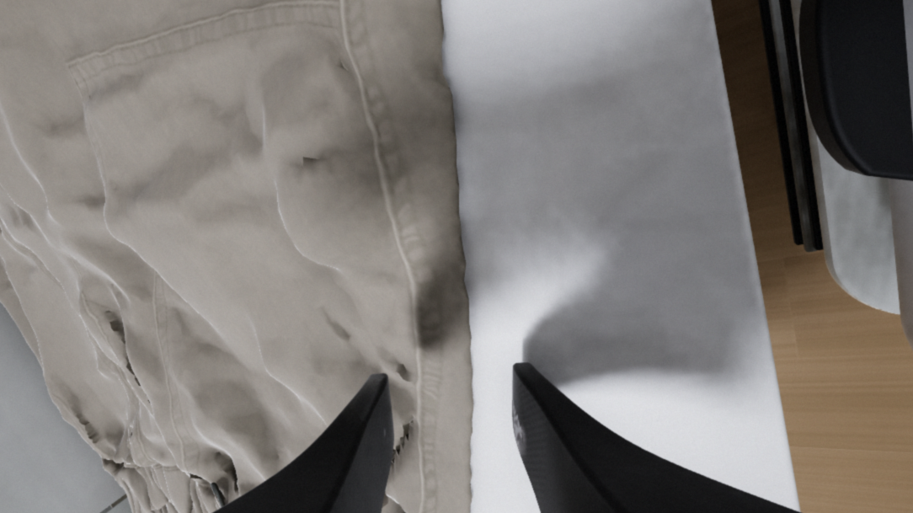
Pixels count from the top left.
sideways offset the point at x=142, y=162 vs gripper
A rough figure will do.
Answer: Left: 13cm.
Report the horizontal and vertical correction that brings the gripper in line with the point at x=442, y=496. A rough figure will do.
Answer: Left: 0cm, then down: 6cm.
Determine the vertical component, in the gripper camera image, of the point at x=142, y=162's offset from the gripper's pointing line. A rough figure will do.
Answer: Up: 6cm.
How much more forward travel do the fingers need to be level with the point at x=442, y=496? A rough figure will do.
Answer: 2cm.
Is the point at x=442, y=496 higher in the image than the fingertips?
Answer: No.
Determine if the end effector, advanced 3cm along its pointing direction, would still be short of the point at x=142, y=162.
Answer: Yes.
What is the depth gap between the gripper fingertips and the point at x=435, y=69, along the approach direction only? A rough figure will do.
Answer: 1cm.
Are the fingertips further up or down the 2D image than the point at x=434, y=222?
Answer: Down.
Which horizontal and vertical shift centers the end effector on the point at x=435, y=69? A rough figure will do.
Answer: Left: 0cm, then up: 9cm.
